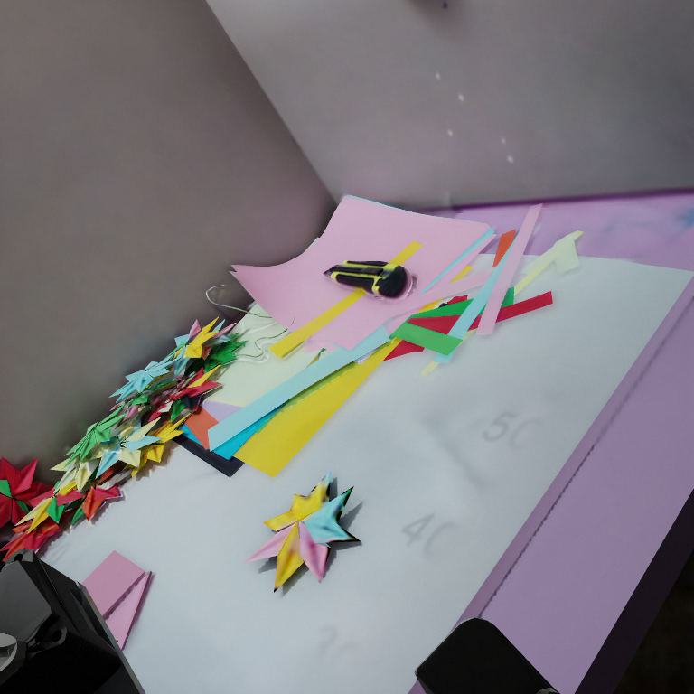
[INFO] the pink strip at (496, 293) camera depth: 69.0 cm
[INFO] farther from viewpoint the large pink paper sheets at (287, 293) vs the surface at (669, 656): The surface at (669, 656)
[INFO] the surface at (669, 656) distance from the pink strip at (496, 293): 75.2 cm
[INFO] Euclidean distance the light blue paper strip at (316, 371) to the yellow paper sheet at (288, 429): 7.2 cm
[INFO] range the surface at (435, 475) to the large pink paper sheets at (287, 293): 42.9 cm
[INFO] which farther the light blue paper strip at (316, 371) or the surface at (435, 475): The light blue paper strip at (316, 371)
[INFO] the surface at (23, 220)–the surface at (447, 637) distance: 79.5 cm
